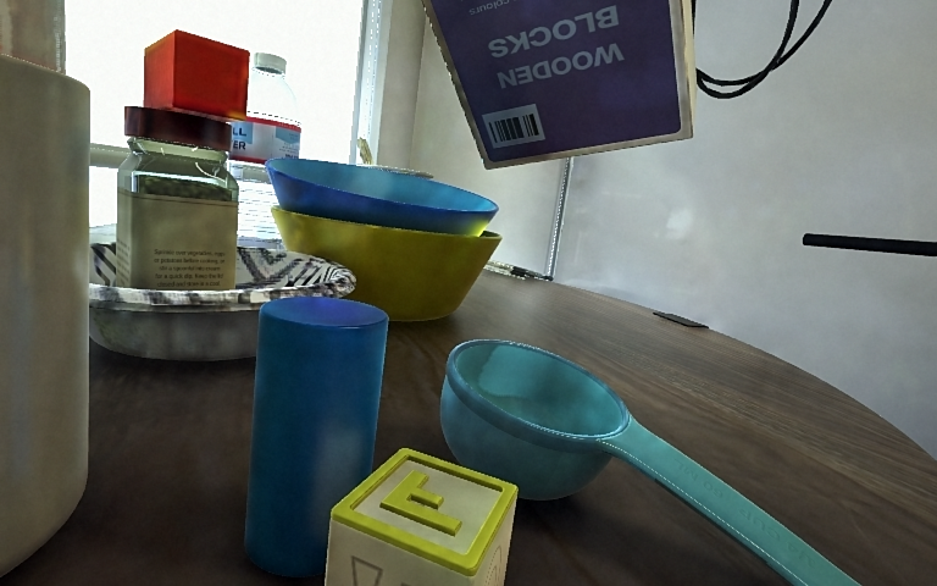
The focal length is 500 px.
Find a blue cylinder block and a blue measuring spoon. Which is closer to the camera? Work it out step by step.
Blue cylinder block: at (341, 364), depth ≈ 10.7 cm
Blue measuring spoon: at (511, 418), depth ≈ 13.7 cm
Depths: 10.7 < 13.7
Closer to the camera: blue cylinder block
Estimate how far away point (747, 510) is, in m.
0.134
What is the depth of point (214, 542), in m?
0.123
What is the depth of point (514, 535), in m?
0.141
